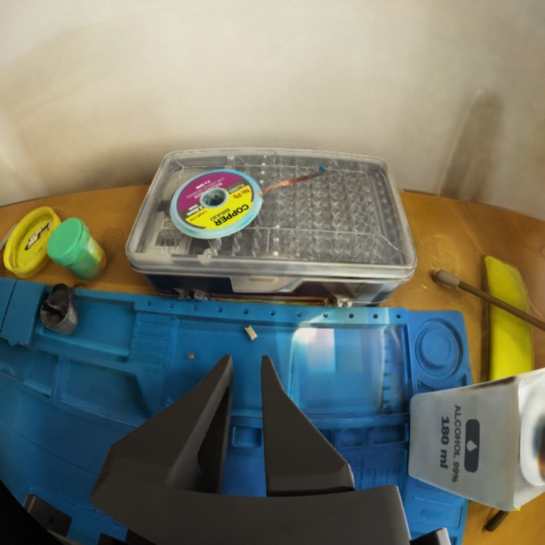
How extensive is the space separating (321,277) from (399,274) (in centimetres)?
4.0

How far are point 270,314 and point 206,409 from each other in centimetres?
8.3

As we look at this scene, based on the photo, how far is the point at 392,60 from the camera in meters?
0.12

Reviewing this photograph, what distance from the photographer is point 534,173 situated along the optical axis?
0.17 metres

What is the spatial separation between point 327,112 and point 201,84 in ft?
0.30

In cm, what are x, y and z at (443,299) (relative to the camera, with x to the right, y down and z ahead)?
(12.2, 2.0, 16.6)

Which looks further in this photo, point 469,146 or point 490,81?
point 469,146

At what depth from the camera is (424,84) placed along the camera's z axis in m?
0.13

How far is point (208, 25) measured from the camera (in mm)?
109

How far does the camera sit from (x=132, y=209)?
20.6 centimetres

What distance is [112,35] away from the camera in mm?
103

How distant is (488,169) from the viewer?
183 mm

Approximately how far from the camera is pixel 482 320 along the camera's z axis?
15.7 centimetres

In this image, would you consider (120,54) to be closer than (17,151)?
Yes

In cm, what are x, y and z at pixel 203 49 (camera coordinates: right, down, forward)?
(-4.3, -13.9, 12.4)

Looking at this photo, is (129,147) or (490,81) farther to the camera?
(129,147)

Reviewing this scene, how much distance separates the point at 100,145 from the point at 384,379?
0.925 feet
